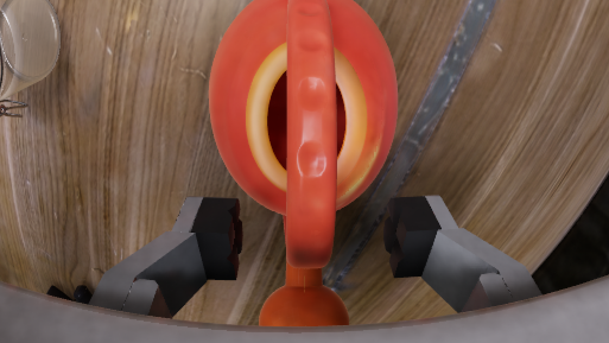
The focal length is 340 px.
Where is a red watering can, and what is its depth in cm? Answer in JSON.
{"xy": [321, 72], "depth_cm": 9.8}
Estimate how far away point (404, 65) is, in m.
0.225
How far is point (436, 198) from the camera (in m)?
0.088
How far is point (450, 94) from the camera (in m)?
0.235
